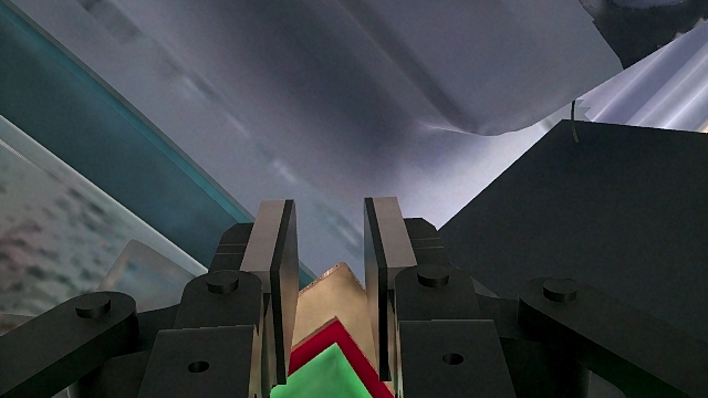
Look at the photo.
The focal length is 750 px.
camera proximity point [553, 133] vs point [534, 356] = Point [534, 356].
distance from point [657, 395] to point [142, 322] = 0.074 m.
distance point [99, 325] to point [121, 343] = 0.004 m.
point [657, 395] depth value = 0.092 m.
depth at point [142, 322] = 0.117 m.
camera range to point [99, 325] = 0.106 m.
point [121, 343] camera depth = 0.108 m.
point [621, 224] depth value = 0.388 m.
